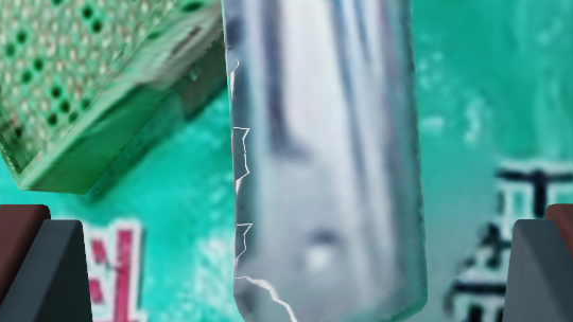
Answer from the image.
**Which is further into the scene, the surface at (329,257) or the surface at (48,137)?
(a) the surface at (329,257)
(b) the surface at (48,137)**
b

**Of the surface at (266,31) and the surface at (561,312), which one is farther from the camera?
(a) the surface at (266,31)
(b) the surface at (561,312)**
a

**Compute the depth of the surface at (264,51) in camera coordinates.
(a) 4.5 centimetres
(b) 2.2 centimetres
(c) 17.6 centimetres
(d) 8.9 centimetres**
d

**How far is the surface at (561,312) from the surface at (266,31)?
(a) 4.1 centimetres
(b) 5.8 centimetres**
a

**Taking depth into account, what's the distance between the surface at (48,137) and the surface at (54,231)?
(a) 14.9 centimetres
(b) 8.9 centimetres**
a

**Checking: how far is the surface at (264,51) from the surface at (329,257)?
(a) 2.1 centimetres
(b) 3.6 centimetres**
a

